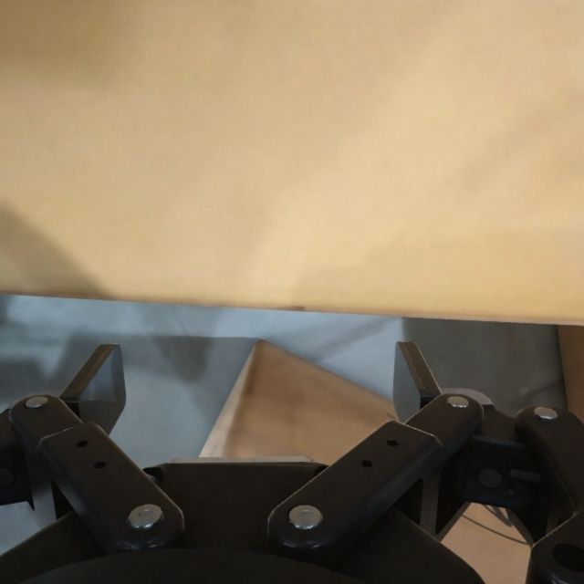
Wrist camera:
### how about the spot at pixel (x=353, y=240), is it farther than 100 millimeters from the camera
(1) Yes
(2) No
1

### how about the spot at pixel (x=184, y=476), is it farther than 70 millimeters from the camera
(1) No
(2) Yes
2

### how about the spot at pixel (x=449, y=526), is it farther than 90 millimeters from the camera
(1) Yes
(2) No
1

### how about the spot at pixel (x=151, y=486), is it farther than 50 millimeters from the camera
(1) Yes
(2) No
1

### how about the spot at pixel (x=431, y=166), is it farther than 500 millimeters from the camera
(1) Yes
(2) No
2

